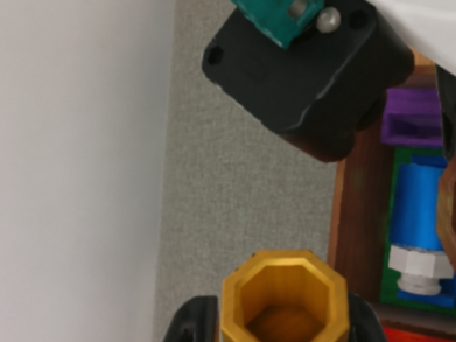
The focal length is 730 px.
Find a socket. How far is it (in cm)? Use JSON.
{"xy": [287, 335], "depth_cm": 9.6}
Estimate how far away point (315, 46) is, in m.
0.14
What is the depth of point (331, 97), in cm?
13.9
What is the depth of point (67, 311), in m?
0.74
